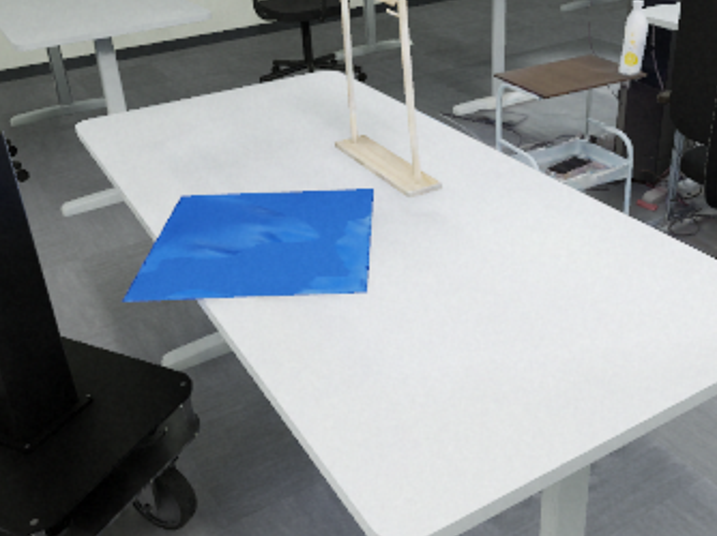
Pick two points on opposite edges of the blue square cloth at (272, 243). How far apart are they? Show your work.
Physical span: about 39.8 cm
Edges: (152, 248), (370, 240)
Span in the image = sqrt((370 - 152)^2 + (248 - 240)^2) = 218 px
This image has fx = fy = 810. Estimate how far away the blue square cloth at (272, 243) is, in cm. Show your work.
Depth = focal length * physical span / span in the image = 810 * 39.8 / 218 = 147.9 cm
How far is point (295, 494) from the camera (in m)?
1.912
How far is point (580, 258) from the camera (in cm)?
137.0
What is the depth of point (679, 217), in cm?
304.9
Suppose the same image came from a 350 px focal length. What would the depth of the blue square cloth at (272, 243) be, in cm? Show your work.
Depth = focal length * physical span / span in the image = 350 * 39.8 / 218 = 63.9 cm
